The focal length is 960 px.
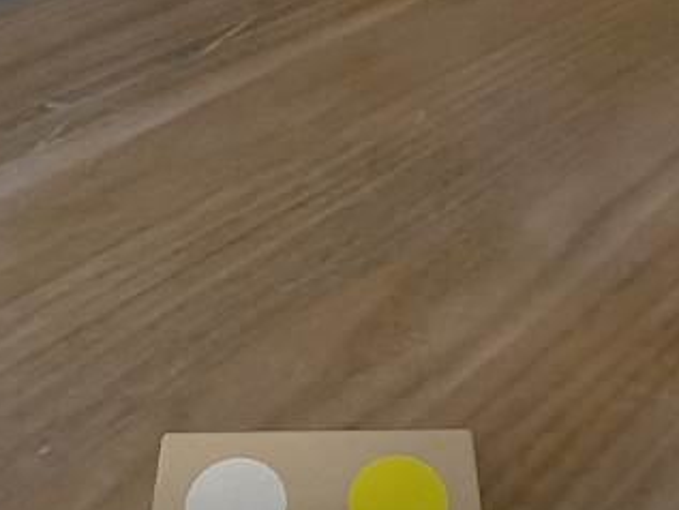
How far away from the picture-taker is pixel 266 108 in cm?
28.2

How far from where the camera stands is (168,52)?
299mm

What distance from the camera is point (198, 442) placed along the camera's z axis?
0.156m

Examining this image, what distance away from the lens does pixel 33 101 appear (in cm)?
28.4

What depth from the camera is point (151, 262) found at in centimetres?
24.4

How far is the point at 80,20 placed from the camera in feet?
1.018

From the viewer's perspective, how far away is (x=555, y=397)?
8.61 inches

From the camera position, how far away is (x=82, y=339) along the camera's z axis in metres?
0.229

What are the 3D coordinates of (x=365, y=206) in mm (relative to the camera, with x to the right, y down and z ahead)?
(7, -13, 257)

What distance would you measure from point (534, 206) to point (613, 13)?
9.8 cm

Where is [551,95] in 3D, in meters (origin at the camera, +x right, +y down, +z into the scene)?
(0.065, -0.049, 0.287)

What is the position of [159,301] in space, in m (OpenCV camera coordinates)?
(-0.043, 0.011, 0.236)

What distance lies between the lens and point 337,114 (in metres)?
0.281

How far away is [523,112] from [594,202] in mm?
40
